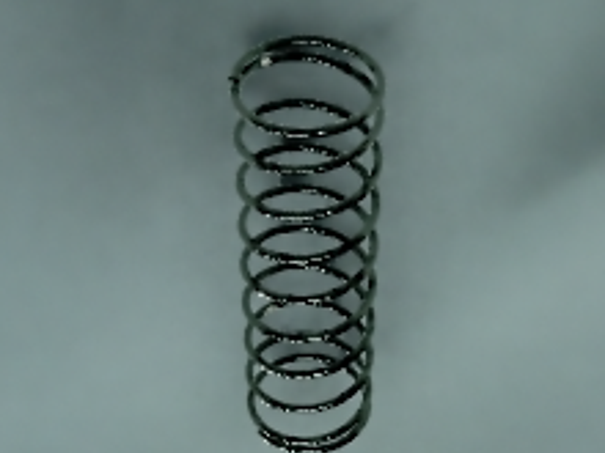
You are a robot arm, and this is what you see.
Quick one: how much further out is the surface at <471, 443> than the surface at <479, 72>? Depth difference is 4.3 centimetres.
Give me the range from the camera to the metal spring located at <287, 446>. About 15.9 centimetres from the camera.
Taking depth into account, what's the distance between the metal spring located at <287, 446> and the surface at <592, 86>? My estimate is 5.6 centimetres.
camera to the surface at <174, 4> distance pls 13.4 centimetres, roughly.
Give me the range from the camera to the surface at <97, 221>. About 15.5 centimetres from the camera.
the surface at <466, 273> vs the surface at <306, 168>, which is further away The surface at <466, 273> is farther.
Depth of the surface at <592, 86> from the viewer? That's 14.0 centimetres.
How far apart, point to point, are the surface at <174, 4> and the surface at <471, 443>? I get 8.0 centimetres.
